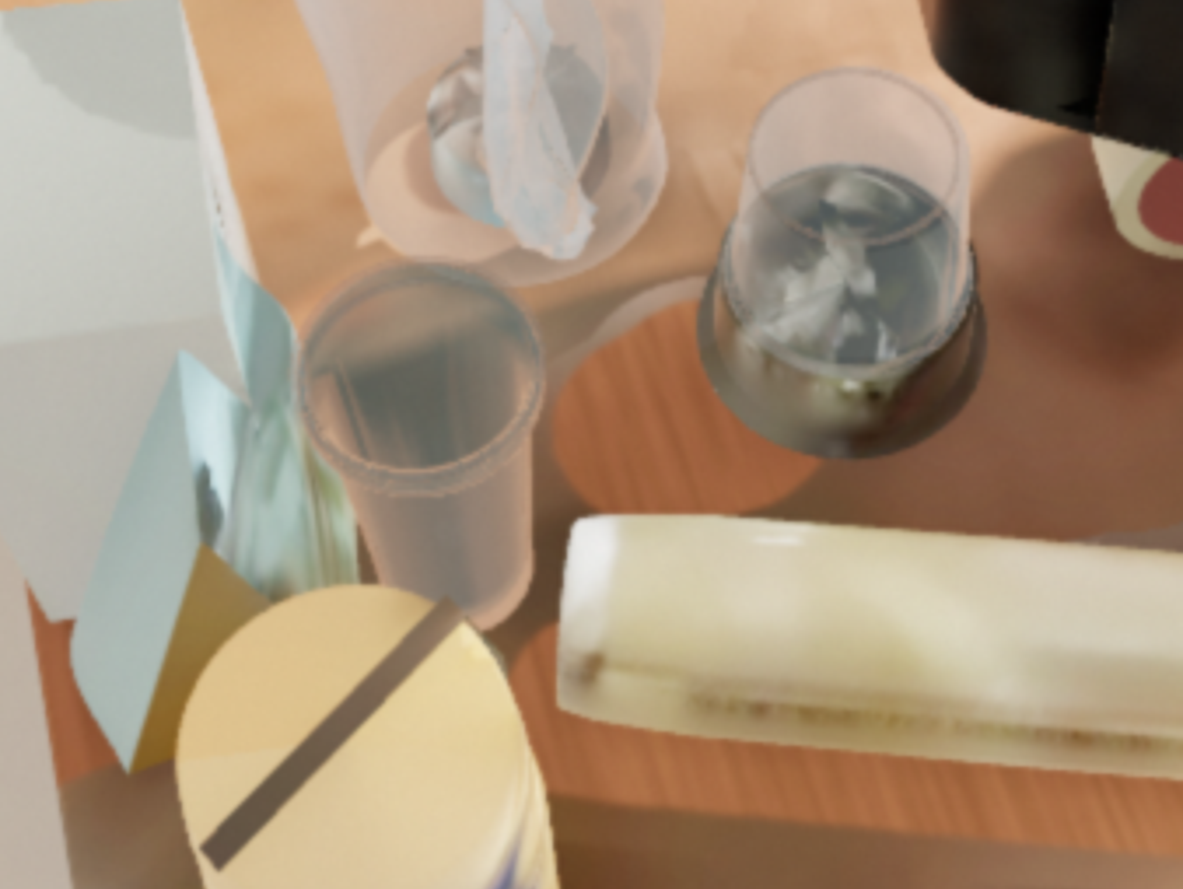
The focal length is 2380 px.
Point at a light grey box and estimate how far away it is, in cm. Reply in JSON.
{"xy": [36, 313], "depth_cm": 63.8}
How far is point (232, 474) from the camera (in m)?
0.67
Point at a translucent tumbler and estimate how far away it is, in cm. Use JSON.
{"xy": [467, 400], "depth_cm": 74.2}
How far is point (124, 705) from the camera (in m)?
0.73
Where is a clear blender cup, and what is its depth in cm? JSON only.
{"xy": [852, 152], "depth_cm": 74.3}
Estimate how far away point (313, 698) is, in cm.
54.3
